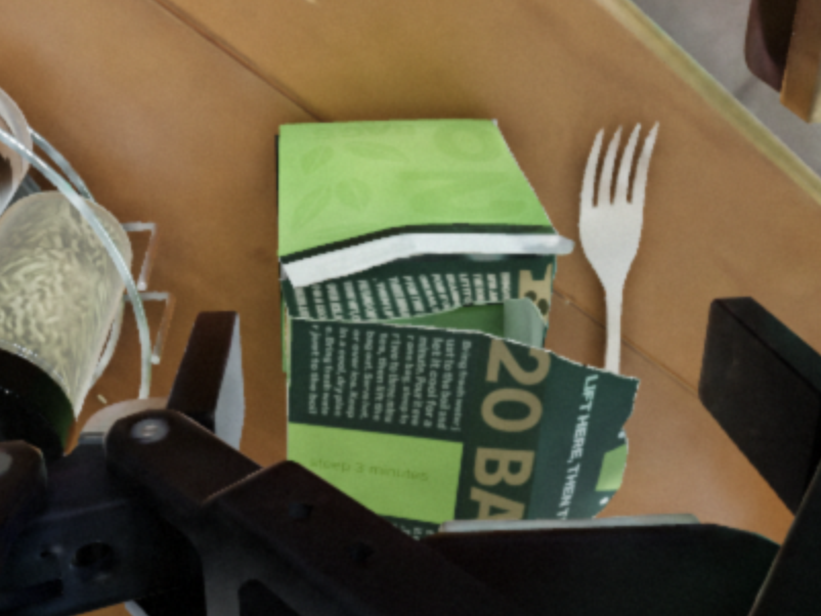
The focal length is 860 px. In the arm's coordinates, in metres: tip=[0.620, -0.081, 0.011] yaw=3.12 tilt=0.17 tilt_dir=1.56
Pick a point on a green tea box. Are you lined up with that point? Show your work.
Green tea box: at (430, 228)
Where the gripper would land: (422, 164)
Error right in the picture: about -0.002 m
Error up in the picture: about 0.003 m
Picture right, in the arm's axes = (cos(yaw), sin(yaw)) = (cos(3.12), sin(3.12)) = (-1.000, 0.022)
Picture up, in the arm's axes = (-sin(yaw), cos(yaw)) = (-0.022, -1.000)
Move = error right * picture right + error up * picture up = -0.002 * (-1.000, 0.022) + 0.003 * (-0.022, -1.000) = (0.002, -0.003) m
Target = tip + move = (0.620, -0.081) + (0.002, -0.003) = (0.622, -0.084) m
Length of the move = sqrt(0.002^2 + (-0.003)^2) = 0.004 m
Lined up (within 0.02 m)? 0.004 < 0.02, so yes
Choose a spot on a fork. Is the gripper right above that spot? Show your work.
Fork: at (617, 242)
Where the gripper would land: (422, 164)
Error right in the picture: about 0.073 m
Error up in the picture: about -0.047 m
Picture right, in the arm's axes = (cos(yaw), sin(yaw)) = (cos(3.12), sin(3.12)) = (-1.000, 0.022)
Picture up, in the arm's axes = (-sin(yaw), cos(yaw)) = (-0.022, -1.000)
Move = error right * picture right + error up * picture up = 0.073 * (-1.000, 0.022) + (-0.047) * (-0.022, -1.000) = (-0.072, 0.049) m
Target = tip + move = (0.620, -0.081) + (-0.072, 0.049) = (0.548, -0.032) m
Length of the move = sqrt((-0.072)^2 + 0.049^2) = 0.087 m
Lined up (within 0.02 m)? 0.087 >= 0.02, so no
